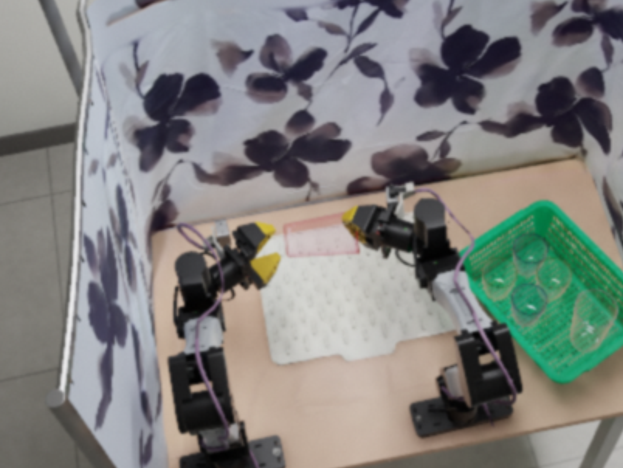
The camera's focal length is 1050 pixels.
### distance from camera to the transparent pink cup @ 326,237 in cm? Leave out the unit.
199

### camera to pixel 422,276 distance pls
Use cm. Leave out the unit.
188

### Checking: how far is the clear cup @ 598,321 from my camera right now in cm? Leave out the unit.
213

### Which lies at the greater depth: pixel 493,174 or pixel 84,451?
pixel 493,174

